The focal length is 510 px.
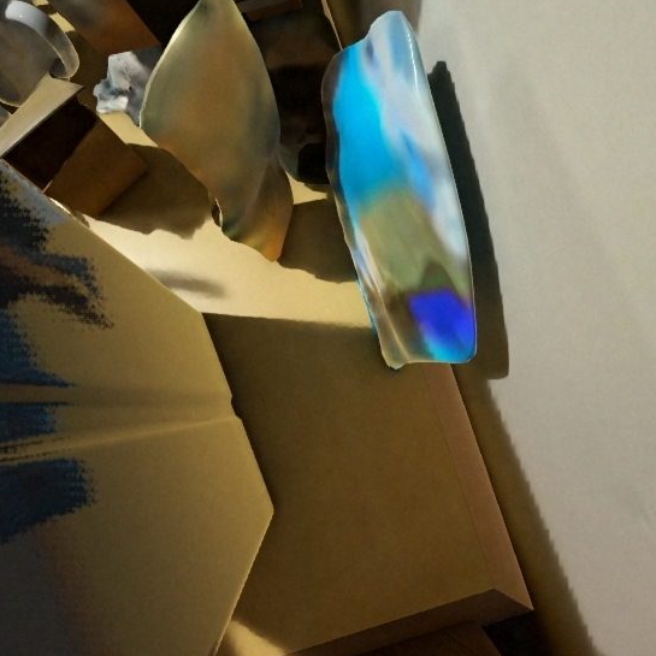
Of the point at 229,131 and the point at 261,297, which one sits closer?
the point at 229,131

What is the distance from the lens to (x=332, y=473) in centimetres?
42.6

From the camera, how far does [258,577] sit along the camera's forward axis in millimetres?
420

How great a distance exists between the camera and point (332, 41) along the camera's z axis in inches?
14.85

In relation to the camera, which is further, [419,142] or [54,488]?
[419,142]

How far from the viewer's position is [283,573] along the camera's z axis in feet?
1.375

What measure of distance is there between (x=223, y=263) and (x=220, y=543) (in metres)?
0.255

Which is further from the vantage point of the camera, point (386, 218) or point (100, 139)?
point (100, 139)

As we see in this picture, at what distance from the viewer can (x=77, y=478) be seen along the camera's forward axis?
15.7 centimetres

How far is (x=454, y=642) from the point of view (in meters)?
0.383

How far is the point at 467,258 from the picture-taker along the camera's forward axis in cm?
22.8

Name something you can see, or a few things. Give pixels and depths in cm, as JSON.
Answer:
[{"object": "blue packet", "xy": [385, 143], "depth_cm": 24.6}, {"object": "small cardboard box", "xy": [86, 159], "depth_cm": 38.6}, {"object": "brown bag", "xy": [212, 90], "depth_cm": 24.4}]

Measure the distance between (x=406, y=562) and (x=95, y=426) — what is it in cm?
30.7

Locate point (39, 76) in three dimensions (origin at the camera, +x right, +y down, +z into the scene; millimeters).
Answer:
(-257, -225, 443)

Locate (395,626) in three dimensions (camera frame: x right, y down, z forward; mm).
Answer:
(52, 226, 410)

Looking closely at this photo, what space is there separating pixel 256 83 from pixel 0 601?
26.2 centimetres

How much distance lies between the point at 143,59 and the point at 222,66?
24.5 cm

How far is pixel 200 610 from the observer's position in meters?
0.207
